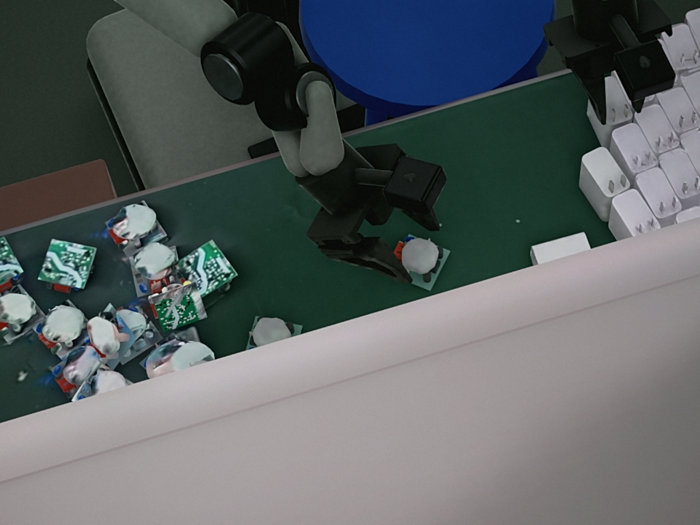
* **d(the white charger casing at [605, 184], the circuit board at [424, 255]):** 0.18 meters
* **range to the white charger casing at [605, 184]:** 1.77 meters
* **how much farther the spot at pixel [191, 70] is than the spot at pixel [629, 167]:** 0.76 meters
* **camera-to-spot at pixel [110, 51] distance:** 2.56 meters
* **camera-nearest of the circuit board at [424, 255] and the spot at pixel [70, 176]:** The circuit board at [424, 255]
